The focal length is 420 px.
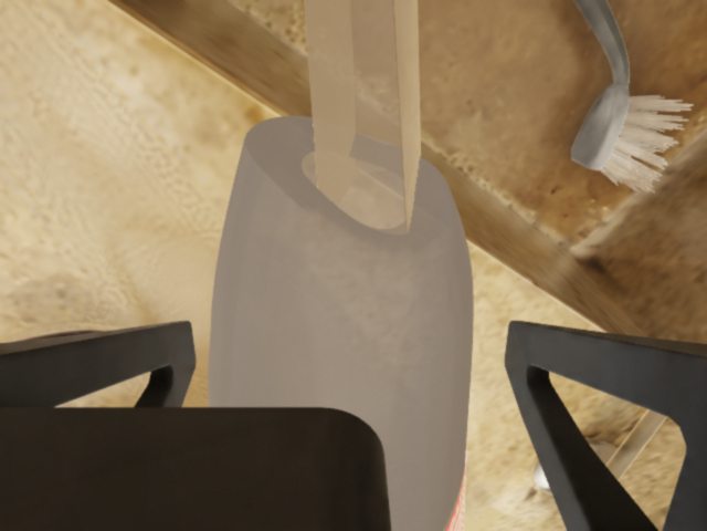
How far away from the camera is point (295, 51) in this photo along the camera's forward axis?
25.4 cm

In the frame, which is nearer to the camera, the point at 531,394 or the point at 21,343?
the point at 21,343

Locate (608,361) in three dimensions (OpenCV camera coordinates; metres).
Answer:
(0.045, 0.017, 0.074)

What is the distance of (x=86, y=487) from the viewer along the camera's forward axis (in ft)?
0.107

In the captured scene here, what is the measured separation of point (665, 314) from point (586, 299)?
63 mm

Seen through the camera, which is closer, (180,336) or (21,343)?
(21,343)

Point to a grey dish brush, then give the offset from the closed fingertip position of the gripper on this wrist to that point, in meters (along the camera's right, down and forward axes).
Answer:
(618, 102), offset (0.154, -0.116, 0.122)

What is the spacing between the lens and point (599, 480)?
87 mm

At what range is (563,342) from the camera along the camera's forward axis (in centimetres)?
8.8

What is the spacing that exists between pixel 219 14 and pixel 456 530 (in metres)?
0.238

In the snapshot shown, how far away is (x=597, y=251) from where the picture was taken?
30.8 cm

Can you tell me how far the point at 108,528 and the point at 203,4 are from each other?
8.85 inches

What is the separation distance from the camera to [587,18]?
0.235m

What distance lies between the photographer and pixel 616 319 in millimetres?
230

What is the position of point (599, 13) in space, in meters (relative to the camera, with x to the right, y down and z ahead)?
(0.134, -0.138, 0.230)

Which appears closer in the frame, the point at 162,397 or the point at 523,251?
the point at 162,397

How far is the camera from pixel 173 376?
106 millimetres

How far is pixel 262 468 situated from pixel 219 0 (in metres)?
0.259
